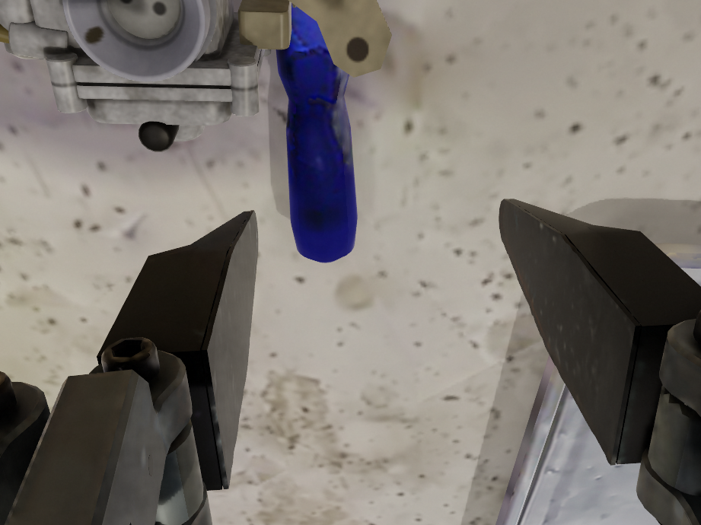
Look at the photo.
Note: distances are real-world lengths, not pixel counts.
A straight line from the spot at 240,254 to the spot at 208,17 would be 9.0 cm long.
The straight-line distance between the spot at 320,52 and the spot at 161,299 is 15.8 cm.
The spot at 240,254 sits 10.6 cm from the camera.
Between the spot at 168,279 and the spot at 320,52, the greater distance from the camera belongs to the spot at 320,52.
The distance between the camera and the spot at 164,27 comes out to 17.9 cm.
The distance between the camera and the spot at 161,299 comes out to 8.5 cm.
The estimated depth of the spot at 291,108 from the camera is 24.2 cm.
